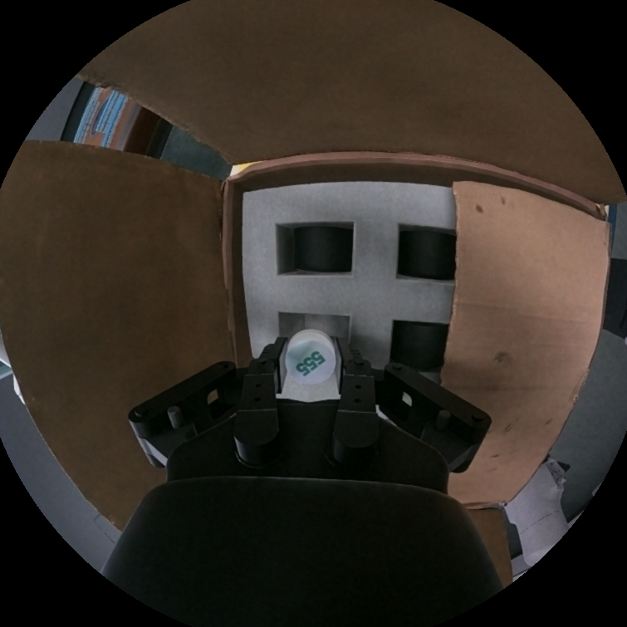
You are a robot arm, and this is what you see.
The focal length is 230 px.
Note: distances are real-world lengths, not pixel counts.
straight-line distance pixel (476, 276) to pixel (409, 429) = 10.1 cm.
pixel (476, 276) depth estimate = 11.9 cm.
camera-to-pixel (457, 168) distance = 11.1 cm.
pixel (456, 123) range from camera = 7.3 cm.
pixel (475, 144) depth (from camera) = 8.5 cm.
